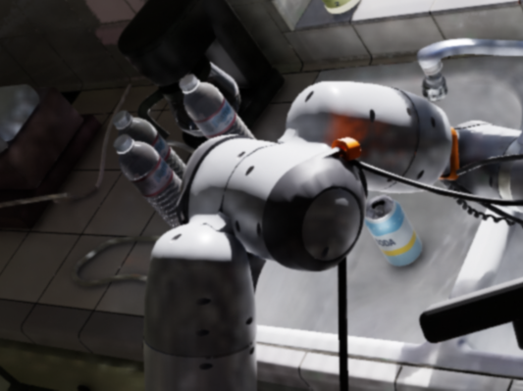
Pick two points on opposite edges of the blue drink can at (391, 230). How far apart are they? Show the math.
Actual size ~ 12.8 cm
Edge pixels: (372, 198), (411, 262)
Size in pixels = sqrt((411 - 372)**2 + (262 - 198)**2) = 75 px
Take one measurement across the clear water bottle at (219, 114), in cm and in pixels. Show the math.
Actual size ~ 6.1 cm
Edge pixels: (200, 129), (230, 106)
Size in pixels = sqrt((230 - 200)**2 + (129 - 106)**2) = 38 px
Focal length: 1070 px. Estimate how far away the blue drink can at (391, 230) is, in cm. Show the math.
Depth = focal length * actual size / size in pixels = 1070 * 12.8 / 75 = 182.6 cm
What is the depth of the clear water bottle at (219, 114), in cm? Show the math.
Depth = focal length * actual size / size in pixels = 1070 * 6.1 / 38 = 171.8 cm
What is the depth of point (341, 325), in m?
0.991
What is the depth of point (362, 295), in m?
1.809
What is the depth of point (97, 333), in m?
1.703
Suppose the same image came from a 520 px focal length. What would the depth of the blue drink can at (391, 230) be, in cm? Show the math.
Depth = focal length * actual size / size in pixels = 520 * 12.8 / 75 = 88.7 cm
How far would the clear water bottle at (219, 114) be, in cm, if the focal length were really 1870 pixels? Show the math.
Depth = focal length * actual size / size in pixels = 1870 * 6.1 / 38 = 300.2 cm
